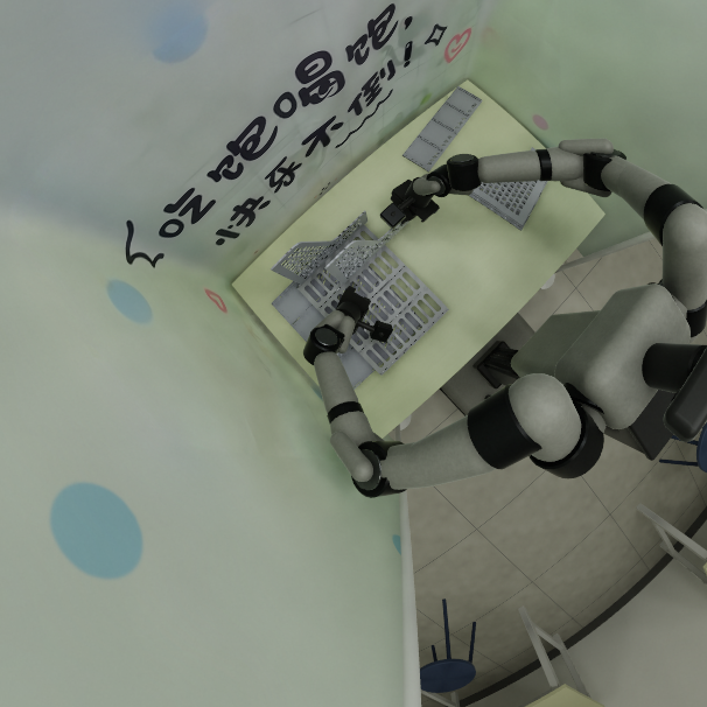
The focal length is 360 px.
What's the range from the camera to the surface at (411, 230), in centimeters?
92.1 cm
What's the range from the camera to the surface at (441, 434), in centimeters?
44.6 cm
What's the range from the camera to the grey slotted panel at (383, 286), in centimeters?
93.1 cm
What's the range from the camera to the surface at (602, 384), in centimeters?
37.3 cm
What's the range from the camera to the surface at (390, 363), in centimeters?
93.8 cm
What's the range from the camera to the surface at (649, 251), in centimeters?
150.5 cm
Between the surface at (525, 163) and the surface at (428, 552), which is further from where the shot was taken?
The surface at (428, 552)
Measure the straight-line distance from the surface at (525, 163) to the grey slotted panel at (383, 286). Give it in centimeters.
48.0 cm
